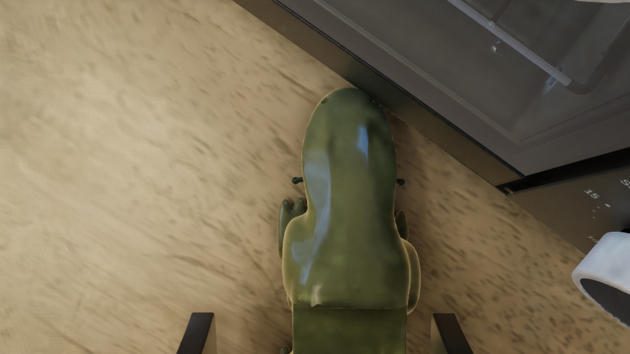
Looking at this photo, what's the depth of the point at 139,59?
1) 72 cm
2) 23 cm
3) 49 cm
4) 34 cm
2
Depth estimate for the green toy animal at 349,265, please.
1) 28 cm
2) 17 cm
2
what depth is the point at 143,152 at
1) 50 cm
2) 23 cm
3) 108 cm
2
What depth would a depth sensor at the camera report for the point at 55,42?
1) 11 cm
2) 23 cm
2
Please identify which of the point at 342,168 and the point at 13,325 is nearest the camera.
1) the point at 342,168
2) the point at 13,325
1
